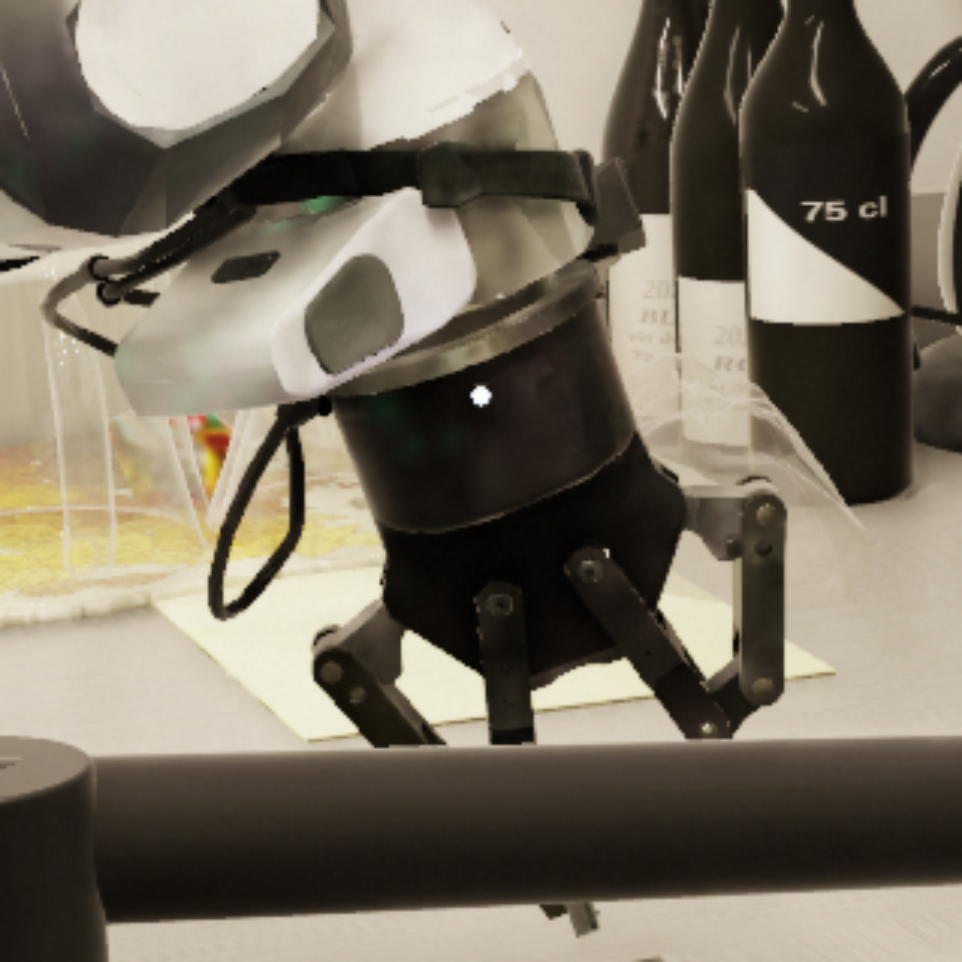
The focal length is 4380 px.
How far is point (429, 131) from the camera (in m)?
1.082
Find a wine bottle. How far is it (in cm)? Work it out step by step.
Position in the image: (857, 336)
Edges: (742, 254), (910, 251)
Size in the image = √((910 − 742)² + (254 − 251)²) = 168 px
Physical size ≈ 7.4 cm
Distance from the camera = focal length × physical size ÷ size in the image = 4380 × 7.4 ÷ 168 = 192.9 cm
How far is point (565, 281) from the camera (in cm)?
112.8
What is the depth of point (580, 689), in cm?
165.9
